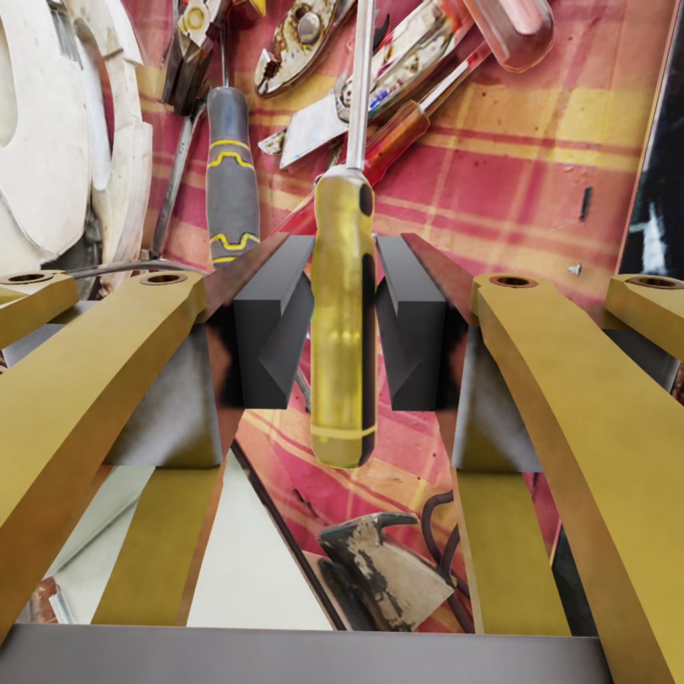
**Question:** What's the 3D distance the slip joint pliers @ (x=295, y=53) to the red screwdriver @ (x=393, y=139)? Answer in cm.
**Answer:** 9.1 cm.

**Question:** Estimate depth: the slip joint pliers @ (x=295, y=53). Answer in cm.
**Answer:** 24.6 cm.

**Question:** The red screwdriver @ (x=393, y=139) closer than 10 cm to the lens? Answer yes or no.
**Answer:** No.

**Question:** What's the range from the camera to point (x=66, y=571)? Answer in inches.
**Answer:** 9.2 in.

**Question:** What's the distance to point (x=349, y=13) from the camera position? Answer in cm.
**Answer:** 23.5 cm.

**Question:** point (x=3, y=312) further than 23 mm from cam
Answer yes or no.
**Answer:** Yes.

